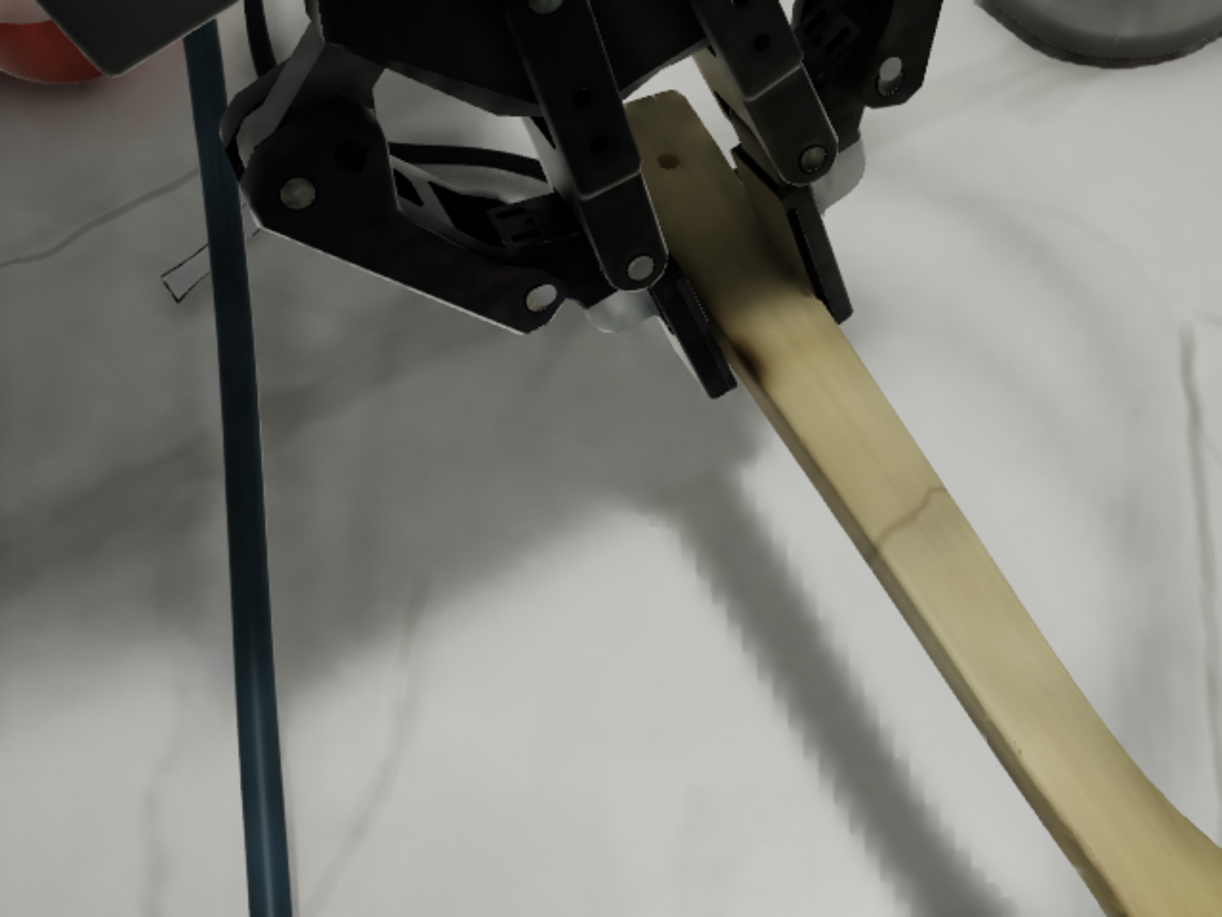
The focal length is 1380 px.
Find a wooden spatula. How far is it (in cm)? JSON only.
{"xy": [1047, 711], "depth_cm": 22.5}
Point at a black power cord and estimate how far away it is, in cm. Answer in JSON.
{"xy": [428, 153], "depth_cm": 40.5}
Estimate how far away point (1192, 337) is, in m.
0.36
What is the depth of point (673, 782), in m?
0.32
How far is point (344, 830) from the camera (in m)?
0.33
